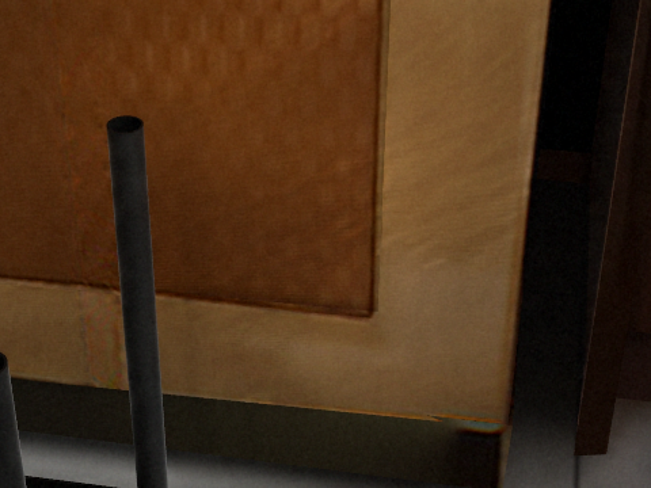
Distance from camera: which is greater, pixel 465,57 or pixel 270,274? Pixel 270,274.
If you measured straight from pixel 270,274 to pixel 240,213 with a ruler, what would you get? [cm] 4.4 cm.
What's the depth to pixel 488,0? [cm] 68.4 cm.
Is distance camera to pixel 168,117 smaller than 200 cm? Yes.
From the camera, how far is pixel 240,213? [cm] 78.8 cm.
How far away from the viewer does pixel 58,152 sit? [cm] 78.3 cm.
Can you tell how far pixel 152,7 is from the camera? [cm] 72.2 cm.
